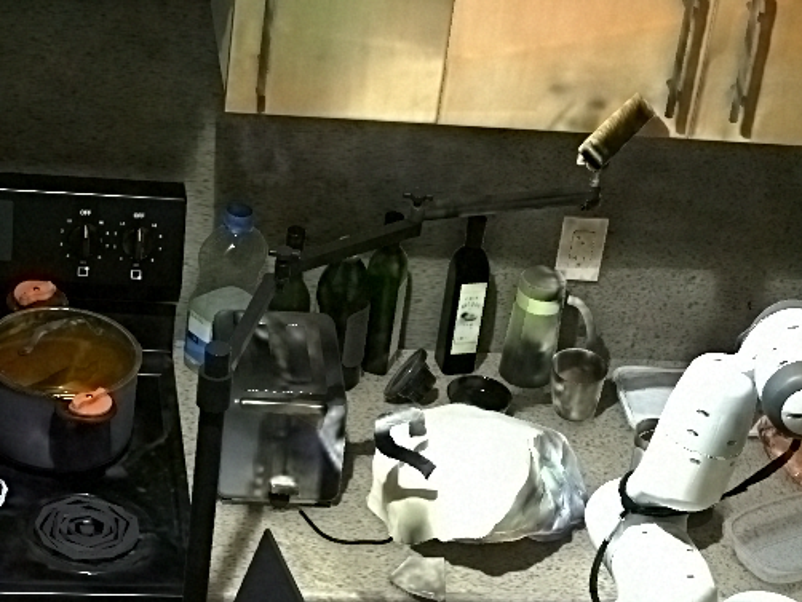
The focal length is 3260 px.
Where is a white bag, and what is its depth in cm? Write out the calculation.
Pixel: (422, 499)
Opposite edges: (372, 474), (584, 470)
Apparent size = sqrt((584 - 372)^2 + (474 - 470)^2) = 212 px
Real size: about 31.2 cm
Distance = focal length * real size / apparent size = 3260 * 31.2 / 212 = 479.8 cm
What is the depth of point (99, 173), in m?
4.82
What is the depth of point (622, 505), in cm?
411.3
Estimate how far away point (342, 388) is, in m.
4.69
